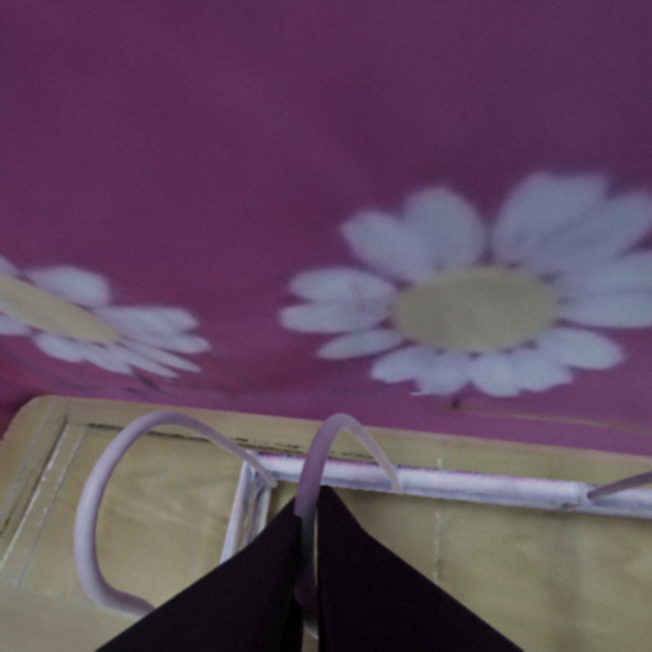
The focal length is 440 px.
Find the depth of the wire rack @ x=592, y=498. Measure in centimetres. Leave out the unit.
21.7

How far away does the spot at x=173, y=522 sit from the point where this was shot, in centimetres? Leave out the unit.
33.2

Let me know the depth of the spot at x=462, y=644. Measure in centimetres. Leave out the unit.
4.0

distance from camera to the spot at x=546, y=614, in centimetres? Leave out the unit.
25.5

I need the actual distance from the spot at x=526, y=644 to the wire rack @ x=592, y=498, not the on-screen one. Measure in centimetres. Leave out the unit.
10.4

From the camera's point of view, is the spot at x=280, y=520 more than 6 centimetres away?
Yes

